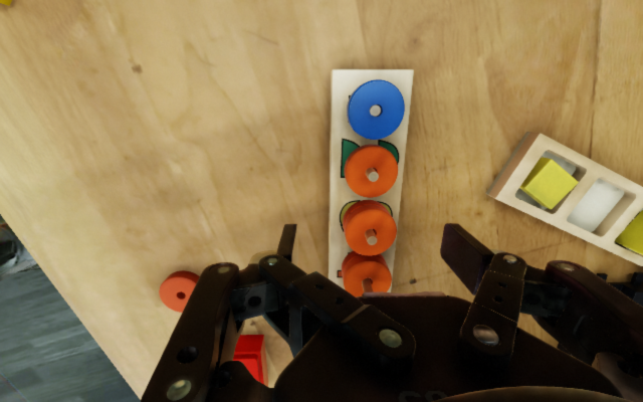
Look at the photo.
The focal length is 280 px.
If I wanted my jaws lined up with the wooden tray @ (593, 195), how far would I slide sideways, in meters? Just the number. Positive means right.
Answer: 0.191
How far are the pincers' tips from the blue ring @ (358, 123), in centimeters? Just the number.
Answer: 6.8
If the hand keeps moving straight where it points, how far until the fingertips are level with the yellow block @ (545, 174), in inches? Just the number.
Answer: 1.5
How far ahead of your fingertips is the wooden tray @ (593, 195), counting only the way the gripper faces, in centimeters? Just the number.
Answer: 4.7
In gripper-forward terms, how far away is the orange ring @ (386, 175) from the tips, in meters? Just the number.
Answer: 0.029
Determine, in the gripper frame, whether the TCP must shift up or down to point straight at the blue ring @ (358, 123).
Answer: up
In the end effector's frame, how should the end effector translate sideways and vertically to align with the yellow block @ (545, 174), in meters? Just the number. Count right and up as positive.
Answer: [0.138, 0.024]
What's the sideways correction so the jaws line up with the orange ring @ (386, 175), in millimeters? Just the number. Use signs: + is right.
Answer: 18
